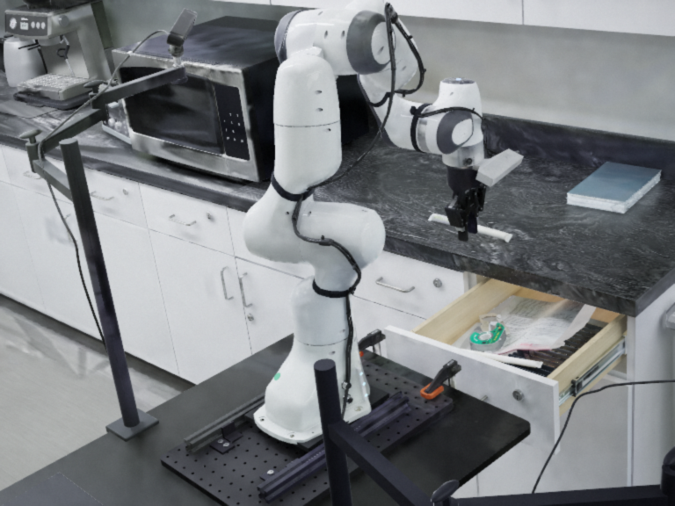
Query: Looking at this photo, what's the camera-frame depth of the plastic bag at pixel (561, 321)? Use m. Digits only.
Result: 2.17
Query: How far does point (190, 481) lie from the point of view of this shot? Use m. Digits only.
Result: 1.72
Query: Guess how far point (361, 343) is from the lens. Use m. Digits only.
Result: 2.02
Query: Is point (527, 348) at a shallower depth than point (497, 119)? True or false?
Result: true
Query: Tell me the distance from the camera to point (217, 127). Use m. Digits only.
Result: 2.78
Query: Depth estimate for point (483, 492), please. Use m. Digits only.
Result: 2.53
